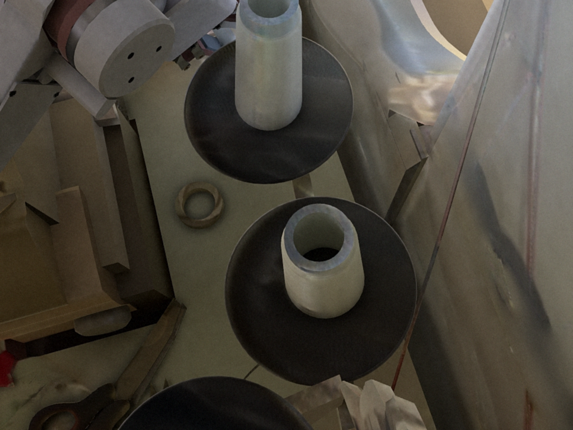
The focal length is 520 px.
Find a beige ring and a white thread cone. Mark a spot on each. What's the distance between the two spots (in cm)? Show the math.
Beige ring: at (184, 194), depth ≈ 61.7 cm
White thread cone: at (261, 96), depth ≈ 33.8 cm
Gap across the image ≈ 11.7 cm
Depth gap = 61.7 − 33.8 = 27.9 cm
Total distance = √(gap across the image² + depth gap²) = √(11.7² + 27.9²) = 30.3 cm
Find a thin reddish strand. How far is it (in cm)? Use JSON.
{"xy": [437, 243], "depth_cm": 34.7}
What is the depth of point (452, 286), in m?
0.520
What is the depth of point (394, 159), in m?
0.529
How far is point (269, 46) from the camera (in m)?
0.290
